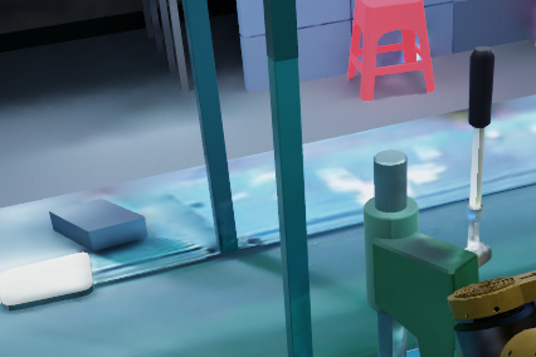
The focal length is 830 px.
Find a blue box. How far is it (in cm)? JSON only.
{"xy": [92, 228], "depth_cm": 160.3}
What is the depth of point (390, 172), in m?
0.922
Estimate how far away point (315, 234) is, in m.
1.602
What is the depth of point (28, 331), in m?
1.408
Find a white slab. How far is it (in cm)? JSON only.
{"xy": [18, 287], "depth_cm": 150.3}
